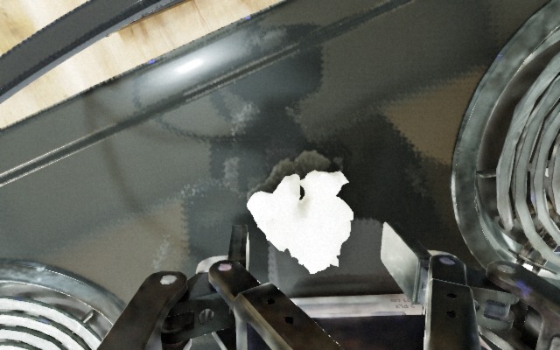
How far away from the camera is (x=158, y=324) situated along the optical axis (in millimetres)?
91

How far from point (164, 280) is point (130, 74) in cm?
12.2

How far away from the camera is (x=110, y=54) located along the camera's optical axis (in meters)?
0.995

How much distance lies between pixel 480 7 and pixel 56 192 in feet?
0.901

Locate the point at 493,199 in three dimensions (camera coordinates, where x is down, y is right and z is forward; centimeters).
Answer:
(2.0, 16.8, 25.9)

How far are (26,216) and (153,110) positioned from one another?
0.105 m

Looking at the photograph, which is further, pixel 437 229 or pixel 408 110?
pixel 437 229

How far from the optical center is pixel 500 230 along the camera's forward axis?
26.0 centimetres

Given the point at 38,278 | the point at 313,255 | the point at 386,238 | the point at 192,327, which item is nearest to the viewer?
the point at 192,327

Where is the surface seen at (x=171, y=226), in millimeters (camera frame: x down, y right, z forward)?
(33, -70, 213)

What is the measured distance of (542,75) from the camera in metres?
0.196

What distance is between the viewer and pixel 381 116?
20.6 cm

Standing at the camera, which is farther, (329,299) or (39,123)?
(329,299)

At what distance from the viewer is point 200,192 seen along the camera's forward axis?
209 mm

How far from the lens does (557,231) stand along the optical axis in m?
0.226

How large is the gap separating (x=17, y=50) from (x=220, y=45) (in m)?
0.165

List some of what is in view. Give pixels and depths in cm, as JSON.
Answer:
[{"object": "crumpled tissue", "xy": [274, 213], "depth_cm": 18.8}]

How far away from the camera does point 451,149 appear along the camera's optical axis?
0.216m
